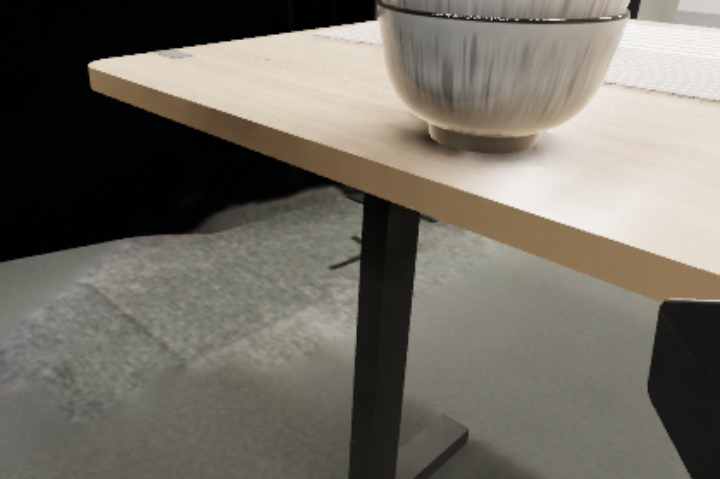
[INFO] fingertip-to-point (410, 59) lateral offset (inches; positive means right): 2.0
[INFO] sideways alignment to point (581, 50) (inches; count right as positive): 4.6
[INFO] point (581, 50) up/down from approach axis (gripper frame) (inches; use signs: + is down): -1.4
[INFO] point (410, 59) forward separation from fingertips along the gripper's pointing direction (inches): 8.6
